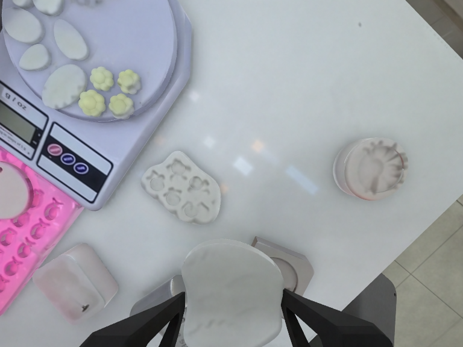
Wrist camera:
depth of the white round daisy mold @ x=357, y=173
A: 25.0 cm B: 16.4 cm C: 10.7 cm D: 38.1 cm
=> B: 16.4 cm
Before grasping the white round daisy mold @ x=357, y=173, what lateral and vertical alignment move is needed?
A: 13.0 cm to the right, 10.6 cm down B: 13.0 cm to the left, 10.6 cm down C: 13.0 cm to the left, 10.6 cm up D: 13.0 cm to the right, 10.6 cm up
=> D: 13.0 cm to the right, 10.6 cm up
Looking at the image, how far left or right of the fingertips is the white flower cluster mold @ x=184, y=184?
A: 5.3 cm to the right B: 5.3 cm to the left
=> B: 5.3 cm to the left
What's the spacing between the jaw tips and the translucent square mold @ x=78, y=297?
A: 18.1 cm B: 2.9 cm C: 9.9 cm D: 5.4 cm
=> A: 18.1 cm
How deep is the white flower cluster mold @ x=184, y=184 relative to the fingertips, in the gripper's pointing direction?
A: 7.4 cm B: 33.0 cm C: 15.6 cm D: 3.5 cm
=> D: 3.5 cm
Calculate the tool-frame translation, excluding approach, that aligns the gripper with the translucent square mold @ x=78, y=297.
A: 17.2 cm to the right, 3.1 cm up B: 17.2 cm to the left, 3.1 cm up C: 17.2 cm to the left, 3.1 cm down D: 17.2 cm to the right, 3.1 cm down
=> C: 17.2 cm to the left, 3.1 cm down
